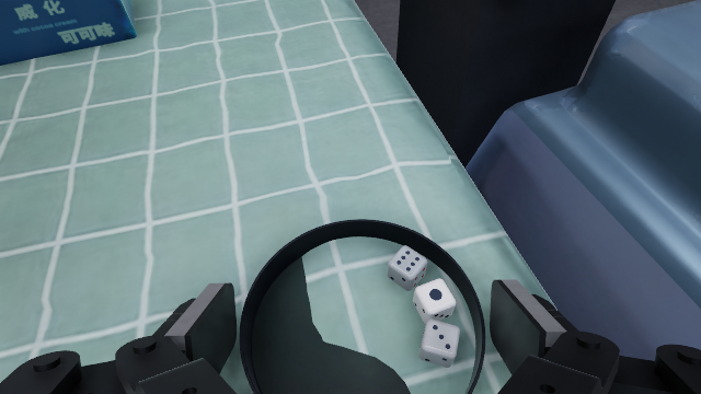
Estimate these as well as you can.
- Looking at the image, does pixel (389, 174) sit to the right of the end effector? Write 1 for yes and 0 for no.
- 1
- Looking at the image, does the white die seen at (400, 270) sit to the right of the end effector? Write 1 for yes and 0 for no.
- 1
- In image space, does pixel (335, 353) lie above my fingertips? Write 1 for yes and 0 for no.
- 0
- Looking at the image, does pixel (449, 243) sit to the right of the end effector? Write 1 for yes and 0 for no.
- 1
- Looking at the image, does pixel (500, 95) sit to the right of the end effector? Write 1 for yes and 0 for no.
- 1
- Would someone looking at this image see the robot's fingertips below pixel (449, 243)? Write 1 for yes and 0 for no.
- 1
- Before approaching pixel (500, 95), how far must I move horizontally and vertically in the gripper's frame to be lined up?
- right by 0.137 m, then up by 0.080 m
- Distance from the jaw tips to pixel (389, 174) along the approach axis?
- 0.062 m
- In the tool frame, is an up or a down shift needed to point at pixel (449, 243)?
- up
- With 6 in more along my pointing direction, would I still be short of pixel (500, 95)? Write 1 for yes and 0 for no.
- 1
